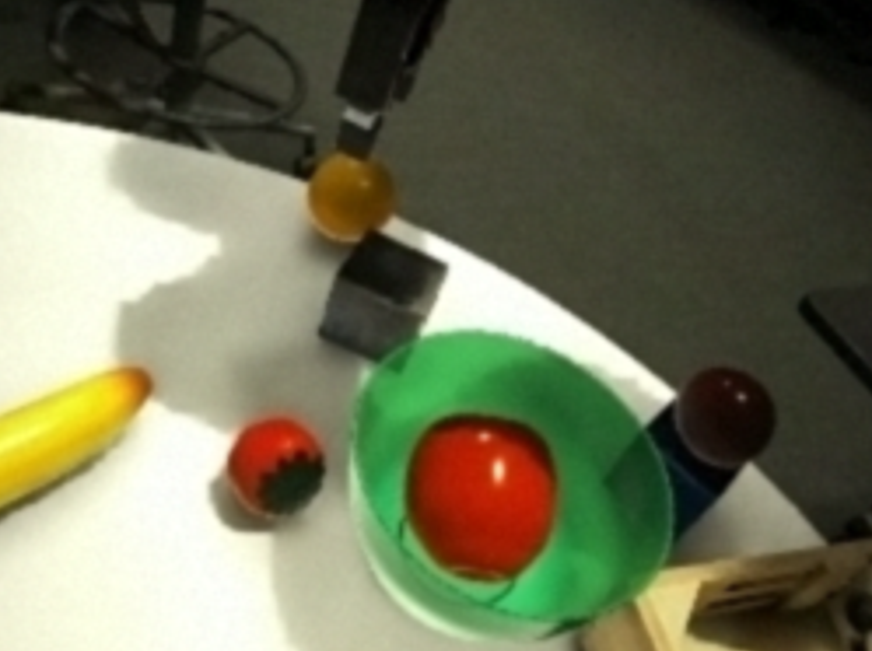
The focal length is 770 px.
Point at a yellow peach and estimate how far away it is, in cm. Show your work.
Position in the image: (355, 187)
Opposite edges: (304, 197), (394, 197)
Span in the image = 394 - 304 = 90 px
Actual span ~ 5.9 cm
Distance from the camera = focal length * actual span / span in the image = 770 * 5.9 / 90 = 50.5 cm
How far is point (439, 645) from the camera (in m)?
0.357
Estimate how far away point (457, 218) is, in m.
1.932
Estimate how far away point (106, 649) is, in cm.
30.8
